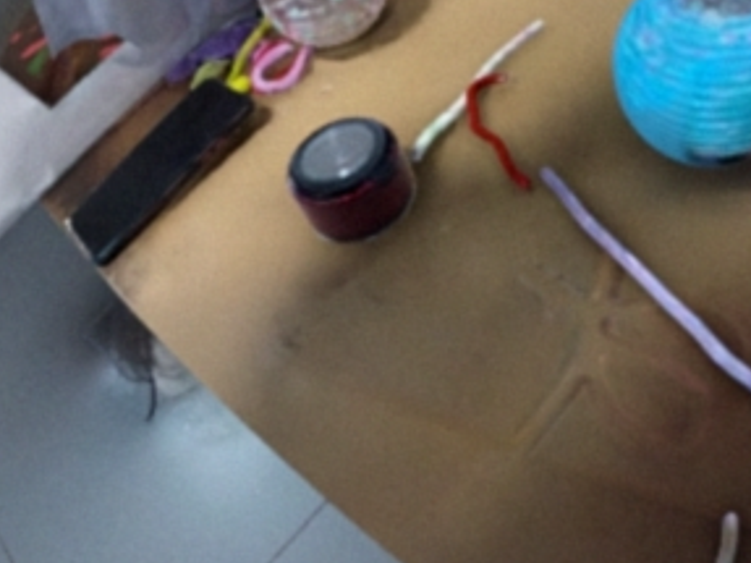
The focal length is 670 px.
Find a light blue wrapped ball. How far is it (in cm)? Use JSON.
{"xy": [702, 27], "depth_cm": 26.5}
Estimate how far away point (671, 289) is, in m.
0.30
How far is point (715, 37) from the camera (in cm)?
26.1
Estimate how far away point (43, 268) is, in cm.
177.8
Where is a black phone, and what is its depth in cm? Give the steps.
Pixel: (171, 153)
Opposite edges: (81, 247), (237, 90)
Size in the image = √((237 - 81)² + (247 - 90)²) = 221 px
Real size ≈ 16.9 cm
Depth = focal length × real size / size in the image = 670 × 16.9 / 221 = 51.2 cm
